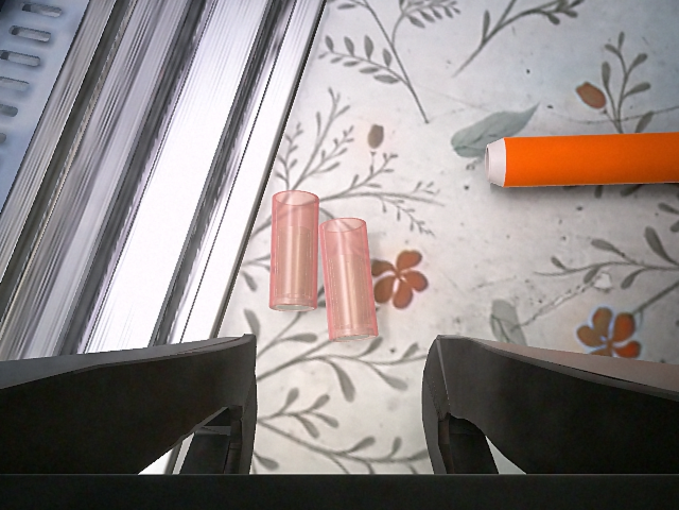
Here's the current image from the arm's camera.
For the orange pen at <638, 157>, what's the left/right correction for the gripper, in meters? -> right: 0.085 meters
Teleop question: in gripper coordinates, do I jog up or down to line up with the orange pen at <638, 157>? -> up
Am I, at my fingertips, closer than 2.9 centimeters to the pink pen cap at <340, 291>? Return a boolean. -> false
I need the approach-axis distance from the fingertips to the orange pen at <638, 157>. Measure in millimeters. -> 79 millimeters
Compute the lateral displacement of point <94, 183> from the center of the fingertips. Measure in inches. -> left: 3.4 inches
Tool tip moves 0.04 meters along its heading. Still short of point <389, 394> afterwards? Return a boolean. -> true
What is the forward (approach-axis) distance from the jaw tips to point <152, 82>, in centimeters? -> 13.2 centimeters
